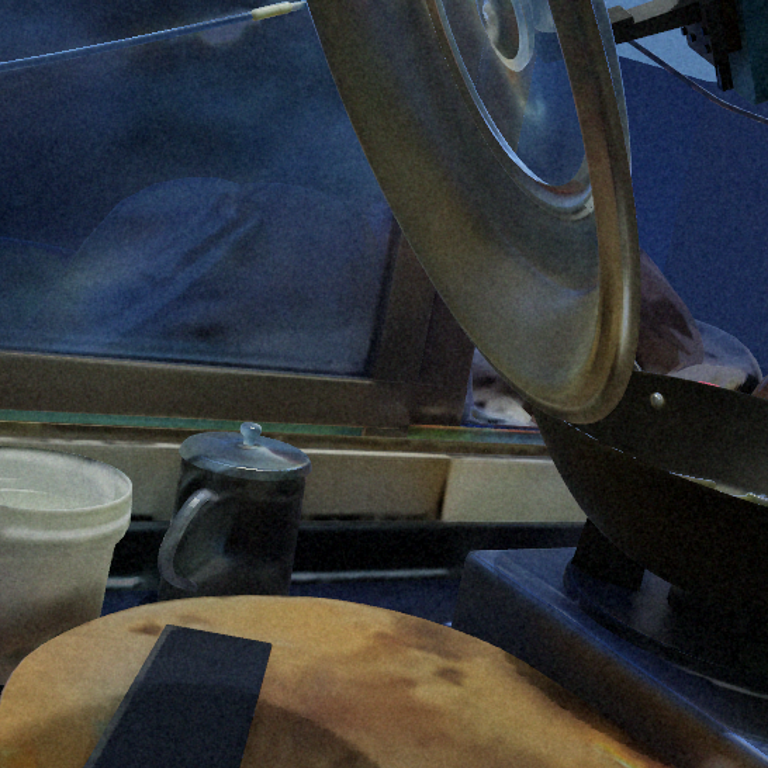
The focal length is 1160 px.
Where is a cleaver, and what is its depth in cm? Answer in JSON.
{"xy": [203, 695], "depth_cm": 64.3}
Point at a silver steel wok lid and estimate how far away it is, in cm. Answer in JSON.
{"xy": [543, 215], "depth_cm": 54.1}
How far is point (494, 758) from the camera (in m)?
0.650
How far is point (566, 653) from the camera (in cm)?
78.7
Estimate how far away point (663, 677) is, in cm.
73.0
